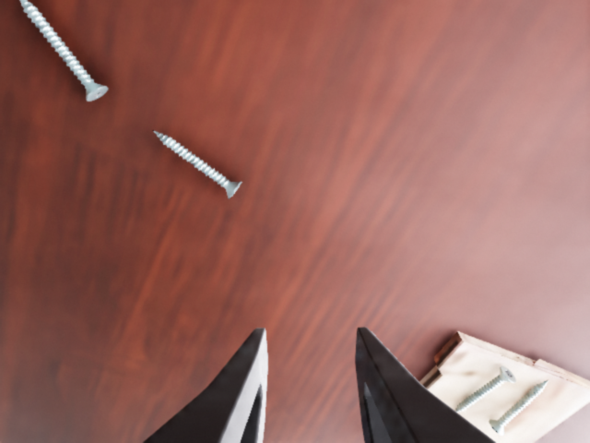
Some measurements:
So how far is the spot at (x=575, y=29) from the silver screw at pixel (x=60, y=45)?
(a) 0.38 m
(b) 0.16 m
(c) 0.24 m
b
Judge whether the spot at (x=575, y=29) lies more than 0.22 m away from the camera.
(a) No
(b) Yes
a
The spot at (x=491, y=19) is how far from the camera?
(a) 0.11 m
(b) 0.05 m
a
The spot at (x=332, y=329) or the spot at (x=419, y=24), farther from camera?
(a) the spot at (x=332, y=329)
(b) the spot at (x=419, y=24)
a
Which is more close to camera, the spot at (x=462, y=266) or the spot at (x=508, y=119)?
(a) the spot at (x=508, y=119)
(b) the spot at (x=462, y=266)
a
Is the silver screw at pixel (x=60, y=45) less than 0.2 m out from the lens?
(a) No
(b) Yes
b
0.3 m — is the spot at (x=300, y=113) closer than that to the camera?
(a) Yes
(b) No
a
